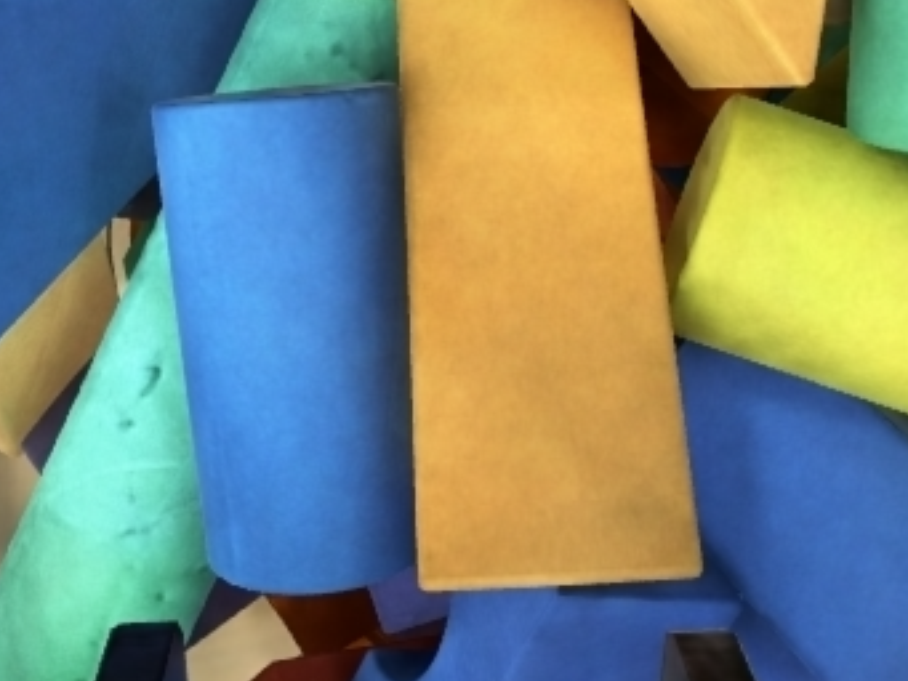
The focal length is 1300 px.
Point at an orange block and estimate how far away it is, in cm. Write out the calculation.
Position in the image: (517, 230)
Opposite edges: (408, 271), (662, 257)
Span in the image = √((662 − 408)² + (271 − 257)²) = 254 px
Real span ≈ 3.7 cm
Depth = focal length × real span / span in the image = 1300 × 3.7 / 254 = 18.9 cm
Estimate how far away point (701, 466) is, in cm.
22.6
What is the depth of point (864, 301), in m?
0.18
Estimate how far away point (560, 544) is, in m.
0.17
